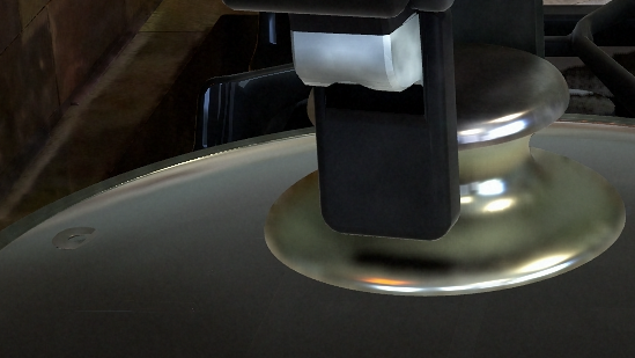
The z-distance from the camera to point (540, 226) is 15in.
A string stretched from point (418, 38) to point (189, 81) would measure 23in.
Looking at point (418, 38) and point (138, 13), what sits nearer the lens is point (418, 38).
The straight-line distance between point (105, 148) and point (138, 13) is 6in.
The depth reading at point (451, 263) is 14in.
